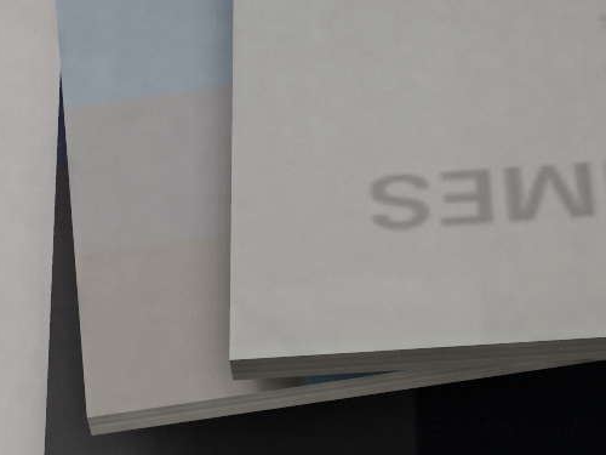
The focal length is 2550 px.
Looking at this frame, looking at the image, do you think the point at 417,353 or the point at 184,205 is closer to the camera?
the point at 417,353

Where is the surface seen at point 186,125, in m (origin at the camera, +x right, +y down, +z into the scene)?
(-0.020, -0.017, 0.434)

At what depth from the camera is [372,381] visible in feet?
1.31

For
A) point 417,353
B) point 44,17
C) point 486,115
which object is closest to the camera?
point 417,353

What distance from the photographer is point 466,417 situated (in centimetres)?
42.0

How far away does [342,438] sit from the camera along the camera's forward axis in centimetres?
41.9

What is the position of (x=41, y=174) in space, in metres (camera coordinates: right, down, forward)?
(-0.051, -0.010, 0.501)

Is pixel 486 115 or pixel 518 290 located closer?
pixel 518 290

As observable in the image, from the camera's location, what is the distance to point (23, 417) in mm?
469

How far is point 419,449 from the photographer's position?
41.7 cm

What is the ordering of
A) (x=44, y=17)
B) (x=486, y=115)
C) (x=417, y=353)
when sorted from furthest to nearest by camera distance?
(x=44, y=17) → (x=486, y=115) → (x=417, y=353)

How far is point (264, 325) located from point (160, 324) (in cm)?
2.5

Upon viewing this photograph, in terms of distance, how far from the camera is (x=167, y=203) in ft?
1.39

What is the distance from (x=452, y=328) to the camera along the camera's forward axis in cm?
38.7

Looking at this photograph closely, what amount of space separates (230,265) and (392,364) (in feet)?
0.10

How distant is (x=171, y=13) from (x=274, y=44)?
0.03 m

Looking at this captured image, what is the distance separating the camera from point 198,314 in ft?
1.34

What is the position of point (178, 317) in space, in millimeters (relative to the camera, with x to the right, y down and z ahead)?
(-20, 14, 409)

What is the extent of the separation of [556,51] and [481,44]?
0.01m

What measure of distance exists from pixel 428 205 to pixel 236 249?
0.102ft

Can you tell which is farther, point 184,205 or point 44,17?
point 44,17

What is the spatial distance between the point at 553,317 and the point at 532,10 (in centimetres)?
6.7

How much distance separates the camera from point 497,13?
0.43 m
